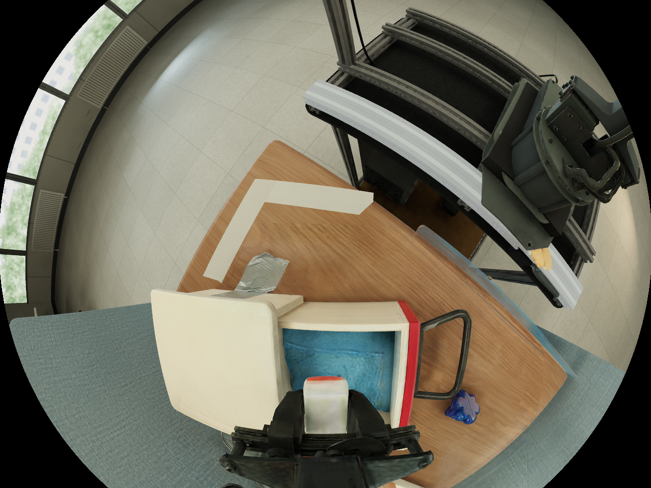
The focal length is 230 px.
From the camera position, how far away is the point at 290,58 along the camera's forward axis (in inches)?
41.56

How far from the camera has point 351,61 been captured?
255 mm

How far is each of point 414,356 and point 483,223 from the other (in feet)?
0.661

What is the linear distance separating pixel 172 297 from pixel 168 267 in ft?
4.092

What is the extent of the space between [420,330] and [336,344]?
0.077 metres

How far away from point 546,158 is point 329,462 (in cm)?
26.2

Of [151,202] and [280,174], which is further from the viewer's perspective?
[151,202]

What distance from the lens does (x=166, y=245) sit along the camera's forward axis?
1.141m

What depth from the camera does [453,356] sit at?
0.685 ft

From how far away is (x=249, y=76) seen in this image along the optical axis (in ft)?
3.637

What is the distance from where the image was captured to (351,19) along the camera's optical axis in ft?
3.268

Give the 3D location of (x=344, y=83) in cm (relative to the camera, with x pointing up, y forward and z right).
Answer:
(25.1, 28.9, 2.9)

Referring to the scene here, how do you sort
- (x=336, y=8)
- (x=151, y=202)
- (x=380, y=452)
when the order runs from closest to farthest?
(x=380, y=452) < (x=336, y=8) < (x=151, y=202)

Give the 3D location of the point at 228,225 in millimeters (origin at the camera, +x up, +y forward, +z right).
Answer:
(25, 280, -129)

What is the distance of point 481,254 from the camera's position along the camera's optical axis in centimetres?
78.5

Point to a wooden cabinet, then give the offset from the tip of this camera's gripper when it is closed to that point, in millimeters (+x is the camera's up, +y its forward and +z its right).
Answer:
(233, 388), offset (-16, 27, -79)

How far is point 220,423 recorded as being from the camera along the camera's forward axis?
15.6 centimetres

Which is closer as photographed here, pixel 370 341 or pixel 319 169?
pixel 370 341
